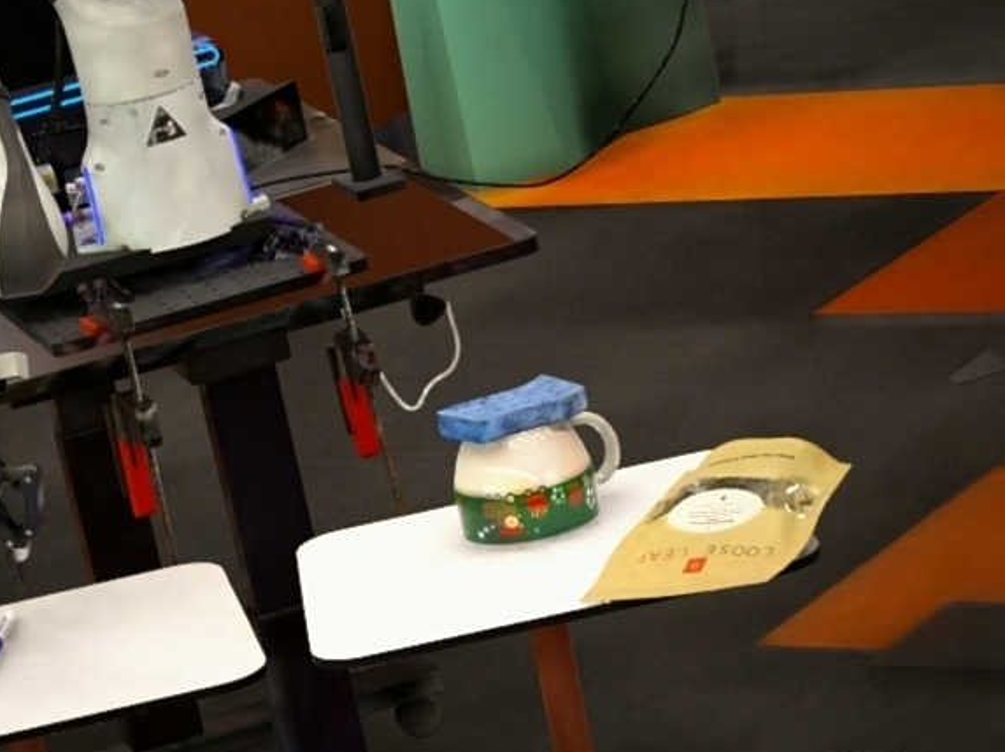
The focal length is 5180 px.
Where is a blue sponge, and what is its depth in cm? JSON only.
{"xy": [488, 412], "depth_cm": 433.7}
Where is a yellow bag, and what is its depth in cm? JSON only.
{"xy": [690, 542], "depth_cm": 419.7}
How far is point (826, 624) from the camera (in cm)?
595.1
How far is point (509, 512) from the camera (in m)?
4.333
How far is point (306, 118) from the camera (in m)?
5.418
